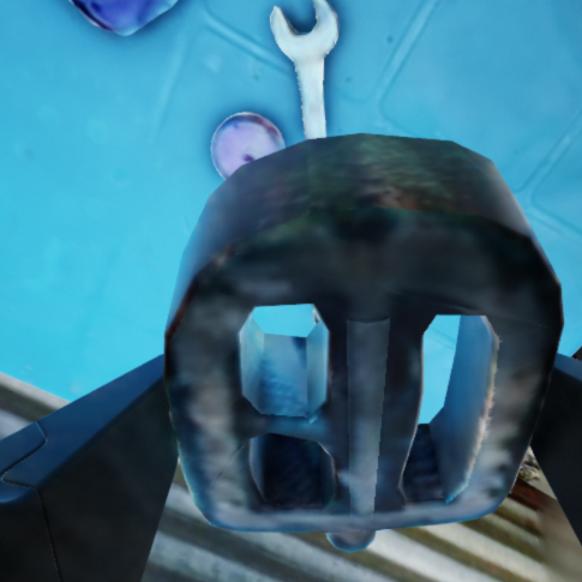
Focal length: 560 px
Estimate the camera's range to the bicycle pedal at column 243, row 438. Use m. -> about 0.095m
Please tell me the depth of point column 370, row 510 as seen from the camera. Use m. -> about 0.112m
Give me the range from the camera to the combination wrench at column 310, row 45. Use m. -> about 0.267m
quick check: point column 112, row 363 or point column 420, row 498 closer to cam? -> point column 420, row 498
